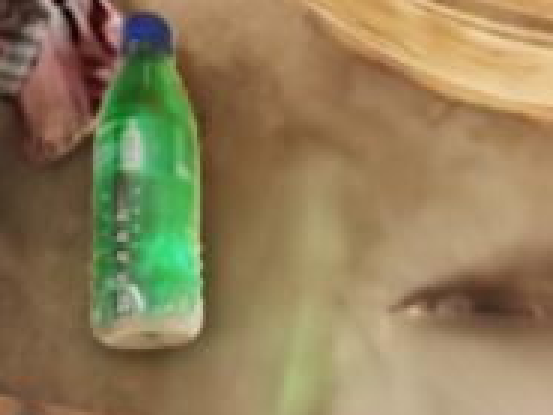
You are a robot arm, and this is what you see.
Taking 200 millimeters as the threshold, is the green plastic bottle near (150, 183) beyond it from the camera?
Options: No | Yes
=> Yes
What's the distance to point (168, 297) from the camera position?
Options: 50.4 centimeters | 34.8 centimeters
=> 34.8 centimeters
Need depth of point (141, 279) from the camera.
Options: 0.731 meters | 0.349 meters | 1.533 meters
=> 0.349 meters
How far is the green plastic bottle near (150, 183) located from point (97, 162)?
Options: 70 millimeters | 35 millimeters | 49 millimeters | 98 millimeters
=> 35 millimeters
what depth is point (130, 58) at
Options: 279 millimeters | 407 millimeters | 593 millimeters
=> 407 millimeters
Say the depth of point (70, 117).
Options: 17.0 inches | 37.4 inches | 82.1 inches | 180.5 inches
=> 17.0 inches
